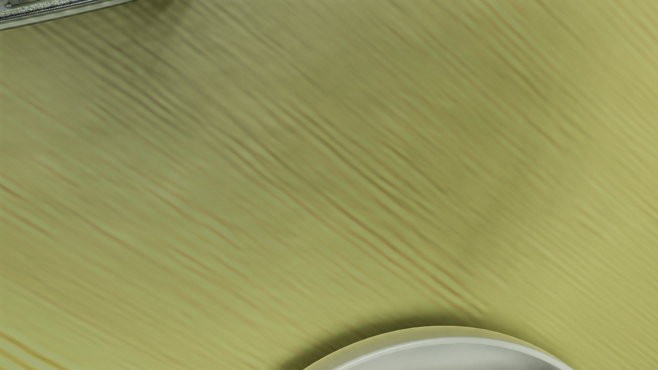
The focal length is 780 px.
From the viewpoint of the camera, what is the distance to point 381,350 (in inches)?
12.65

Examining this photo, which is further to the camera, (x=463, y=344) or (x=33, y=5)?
(x=463, y=344)

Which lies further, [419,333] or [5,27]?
[419,333]

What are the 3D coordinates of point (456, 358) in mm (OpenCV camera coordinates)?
(60, 81, 365)

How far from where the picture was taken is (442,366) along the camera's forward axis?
366 mm

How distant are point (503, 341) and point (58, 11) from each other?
0.742 ft

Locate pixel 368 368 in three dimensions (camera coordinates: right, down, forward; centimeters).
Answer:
(1.8, 8.4, 35.7)

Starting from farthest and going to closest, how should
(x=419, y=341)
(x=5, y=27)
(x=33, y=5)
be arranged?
(x=419, y=341), (x=33, y=5), (x=5, y=27)

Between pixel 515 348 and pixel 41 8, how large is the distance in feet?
0.756

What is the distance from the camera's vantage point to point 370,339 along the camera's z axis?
0.334 metres

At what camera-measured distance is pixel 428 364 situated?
0.363 m

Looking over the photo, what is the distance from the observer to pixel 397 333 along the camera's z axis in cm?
33.5

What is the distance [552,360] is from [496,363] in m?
0.036

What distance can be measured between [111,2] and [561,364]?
24.7cm

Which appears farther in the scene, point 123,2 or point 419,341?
point 419,341

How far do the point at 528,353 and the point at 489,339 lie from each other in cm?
2.0

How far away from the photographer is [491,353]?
0.367 metres

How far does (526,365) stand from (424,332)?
0.070 metres

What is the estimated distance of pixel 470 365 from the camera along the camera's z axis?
36.8cm

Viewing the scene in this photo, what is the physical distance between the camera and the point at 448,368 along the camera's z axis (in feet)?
1.203

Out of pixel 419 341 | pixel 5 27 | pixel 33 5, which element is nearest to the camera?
pixel 5 27

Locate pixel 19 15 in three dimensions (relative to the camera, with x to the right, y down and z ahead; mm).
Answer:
(-87, -48, 221)

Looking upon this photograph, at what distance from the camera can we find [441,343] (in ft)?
1.070
